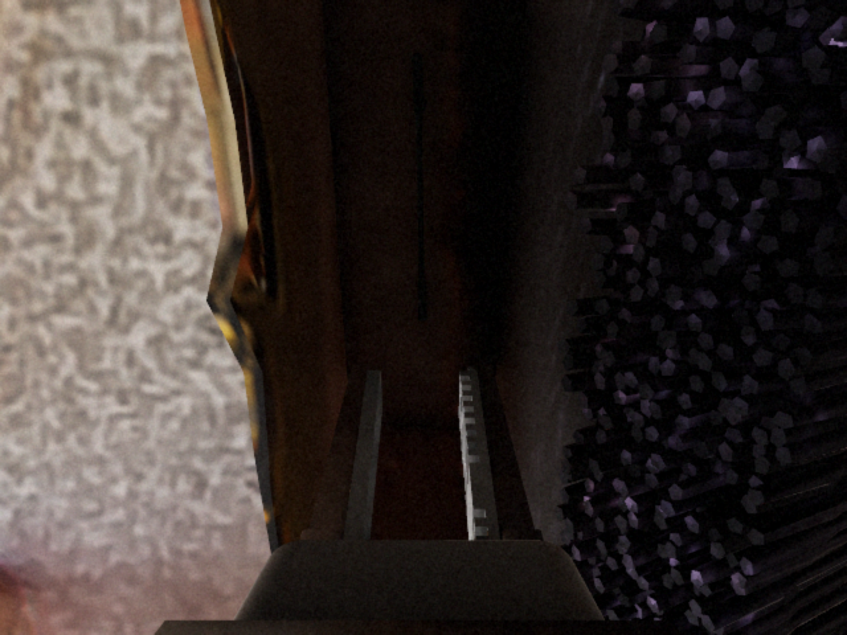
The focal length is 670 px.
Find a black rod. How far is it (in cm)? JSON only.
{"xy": [417, 103], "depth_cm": 26.9}
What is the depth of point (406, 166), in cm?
28.3
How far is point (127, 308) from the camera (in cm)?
31.9
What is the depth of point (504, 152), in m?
0.281
